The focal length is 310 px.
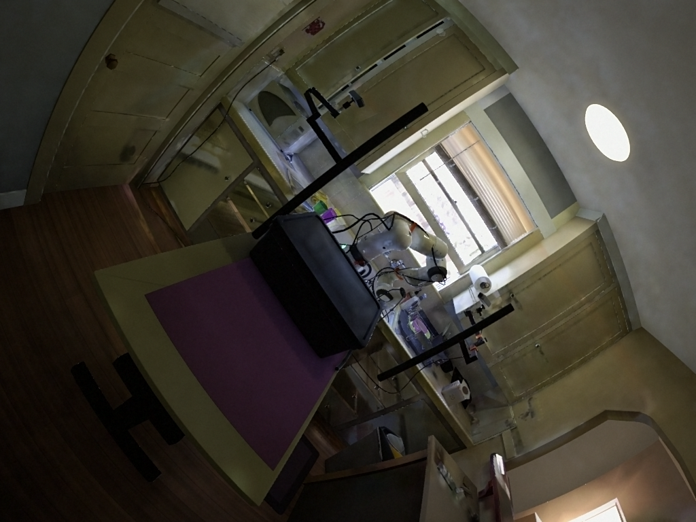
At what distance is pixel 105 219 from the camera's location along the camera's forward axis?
4.911ft

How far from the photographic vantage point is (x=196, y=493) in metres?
1.089

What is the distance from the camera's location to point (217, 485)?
3.960ft

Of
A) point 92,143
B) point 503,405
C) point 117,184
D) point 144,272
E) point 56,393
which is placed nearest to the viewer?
point 144,272

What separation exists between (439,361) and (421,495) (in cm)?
92.3

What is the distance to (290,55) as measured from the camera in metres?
1.681

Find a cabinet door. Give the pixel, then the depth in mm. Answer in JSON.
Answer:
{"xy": [399, 16], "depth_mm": 1491}

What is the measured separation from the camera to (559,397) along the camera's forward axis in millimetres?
1678

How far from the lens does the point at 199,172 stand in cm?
183.5

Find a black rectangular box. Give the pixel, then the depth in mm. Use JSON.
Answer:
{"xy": [345, 305], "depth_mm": 1038}

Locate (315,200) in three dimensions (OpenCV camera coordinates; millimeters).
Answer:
(-201, -379, 1903)

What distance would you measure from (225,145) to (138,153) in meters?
0.604

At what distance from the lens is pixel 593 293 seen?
162.4cm

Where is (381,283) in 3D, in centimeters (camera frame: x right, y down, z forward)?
(19.9, 13.1, 182.7)

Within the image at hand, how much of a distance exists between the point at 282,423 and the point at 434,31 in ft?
6.888

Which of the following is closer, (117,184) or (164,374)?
(164,374)

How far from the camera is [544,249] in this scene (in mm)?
1776

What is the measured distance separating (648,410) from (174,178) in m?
3.367

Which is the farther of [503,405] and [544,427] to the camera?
[503,405]

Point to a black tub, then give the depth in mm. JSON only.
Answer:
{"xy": [270, 257], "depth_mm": 998}
